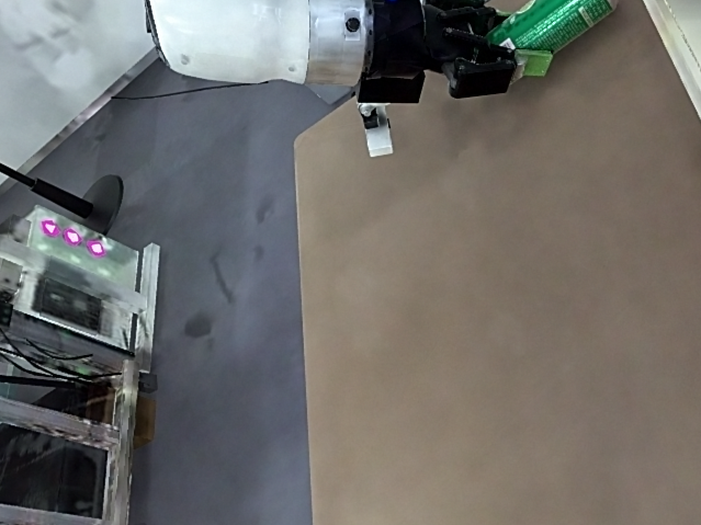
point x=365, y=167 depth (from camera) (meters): 0.84
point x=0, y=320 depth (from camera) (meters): 2.15
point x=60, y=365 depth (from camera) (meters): 2.29
